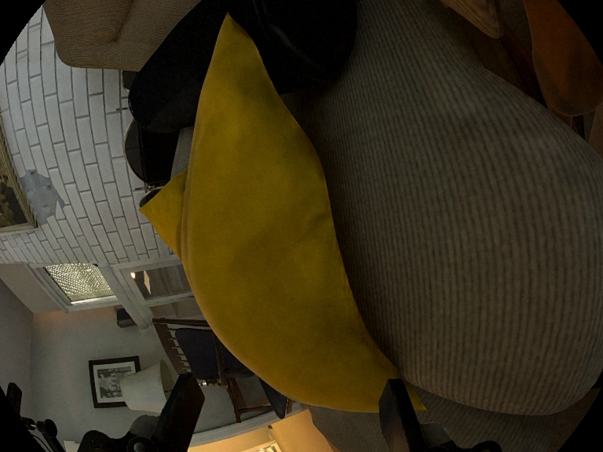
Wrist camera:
- How far from the point at x=114, y=241 is the yellow pillow @ x=319, y=354?
- 1365 millimeters.
- Please tell me the depth of the yellow pillow @ x=319, y=354 as seen from the camera.
- 162 millimeters.
- How far is the wooden chair @ x=193, y=342 from where the picture was taken?
- 933 millimeters.
- Distance from the wooden chair @ x=193, y=342 to the point at x=191, y=83?
- 1067 millimeters.
- How much distance separates the camera from the point at x=337, y=360?
- 158 millimeters.
- Report the depth value at the lamp @ x=144, y=384.
- 1037 millimeters.
- How much farther from the viewer is the point at x=114, y=241 than the point at x=475, y=385?
- 927 millimeters.
